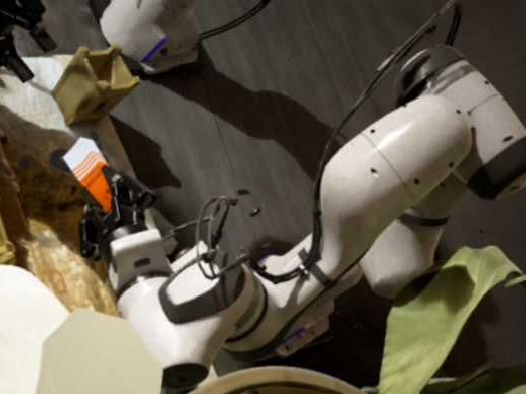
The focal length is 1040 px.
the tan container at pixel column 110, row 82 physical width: 0.5ft
